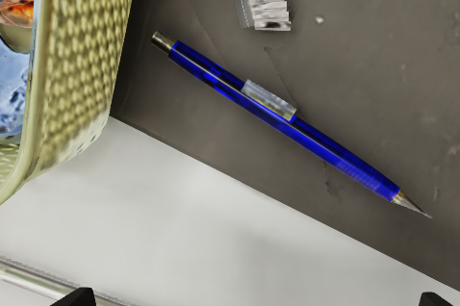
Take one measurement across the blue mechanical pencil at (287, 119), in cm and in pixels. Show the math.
Physical size: about 13.1 cm
Edge pixels: (154, 33), (413, 201)
Size in pixels = sqrt((413 - 154)^2 + (201 - 33)^2) = 309 px
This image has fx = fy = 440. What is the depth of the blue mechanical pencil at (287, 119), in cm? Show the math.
Depth = focal length * physical size / size in pixels = 440 * 13.1 / 309 = 18.7 cm
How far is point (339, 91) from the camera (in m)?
0.19
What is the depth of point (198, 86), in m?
0.19
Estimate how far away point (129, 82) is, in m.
0.20
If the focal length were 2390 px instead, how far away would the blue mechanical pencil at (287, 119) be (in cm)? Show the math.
Depth = focal length * physical size / size in pixels = 2390 * 13.1 / 309 = 101.3 cm
